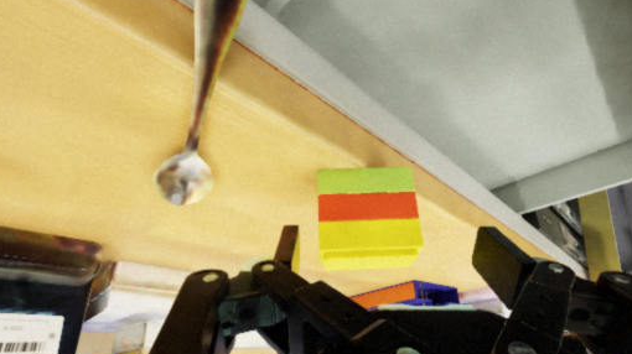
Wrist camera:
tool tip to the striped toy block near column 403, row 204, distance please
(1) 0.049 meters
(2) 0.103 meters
(1)
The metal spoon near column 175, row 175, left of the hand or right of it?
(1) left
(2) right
(1)
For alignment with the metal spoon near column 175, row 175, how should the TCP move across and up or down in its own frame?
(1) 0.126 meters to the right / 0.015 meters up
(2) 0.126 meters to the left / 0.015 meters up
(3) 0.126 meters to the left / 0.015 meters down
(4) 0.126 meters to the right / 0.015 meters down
(2)
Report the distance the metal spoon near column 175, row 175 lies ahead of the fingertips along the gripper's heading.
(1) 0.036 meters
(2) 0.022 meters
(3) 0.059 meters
(3)
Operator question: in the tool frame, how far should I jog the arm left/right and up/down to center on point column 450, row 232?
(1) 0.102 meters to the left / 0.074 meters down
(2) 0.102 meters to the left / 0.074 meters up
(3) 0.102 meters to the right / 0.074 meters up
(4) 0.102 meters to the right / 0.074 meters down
(4)
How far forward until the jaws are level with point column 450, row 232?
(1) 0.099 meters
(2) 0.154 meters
(2)
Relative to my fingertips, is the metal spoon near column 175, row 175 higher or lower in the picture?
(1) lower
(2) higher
(2)
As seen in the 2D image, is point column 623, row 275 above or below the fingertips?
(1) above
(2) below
(2)
